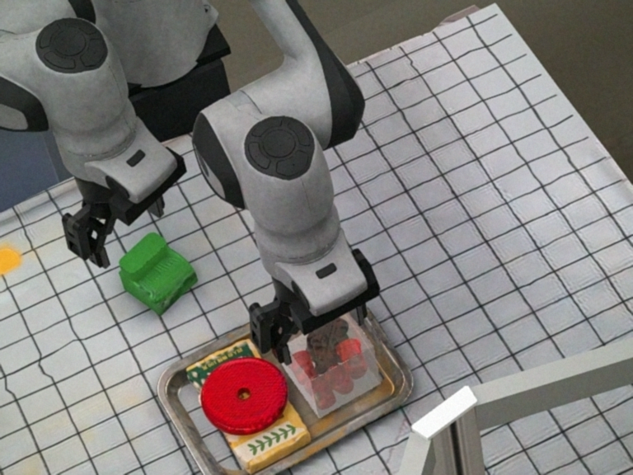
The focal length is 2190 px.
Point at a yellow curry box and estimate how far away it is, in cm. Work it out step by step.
Location: (278, 444)
Endpoints: (235, 454), (301, 421)
Size in the image = sqrt((301 - 235)**2 + (454 - 421)**2) = 74 px
Physical size ~ 8.3 cm
Distance from the camera = focal length * physical size / size in the image = 2190 * 8.3 / 74 = 245.6 cm
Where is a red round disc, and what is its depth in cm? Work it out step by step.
Location: (247, 416)
Endpoints: (200, 396), (288, 396)
Size in the image = 288 - 200 = 88 px
Physical size ~ 9.8 cm
Distance from the camera = focal length * physical size / size in the image = 2190 * 9.8 / 88 = 243.9 cm
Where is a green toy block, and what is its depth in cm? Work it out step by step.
Location: (143, 264)
Endpoints: (130, 249), (178, 298)
Size in the image = sqrt((178 - 130)**2 + (298 - 249)**2) = 69 px
Physical size ~ 8.0 cm
Distance from the camera = focal length * physical size / size in the image = 2190 * 8.0 / 69 = 253.9 cm
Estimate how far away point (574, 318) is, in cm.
246.8
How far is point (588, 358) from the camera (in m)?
1.561
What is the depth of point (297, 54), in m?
2.221
